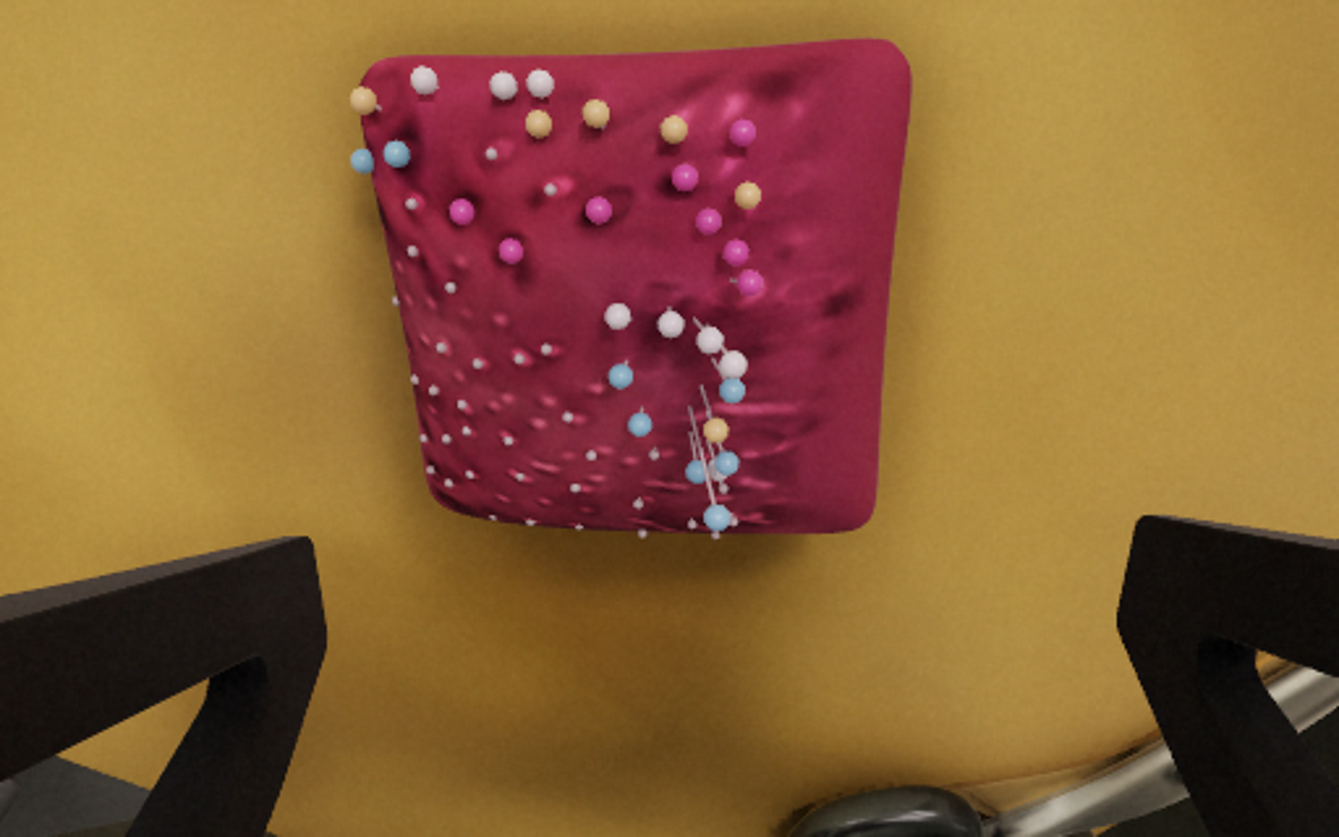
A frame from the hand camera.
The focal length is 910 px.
| width (the crimson pincushion) | 7.9cm |
| distance from camera to the crimson pincushion | 12.9cm |
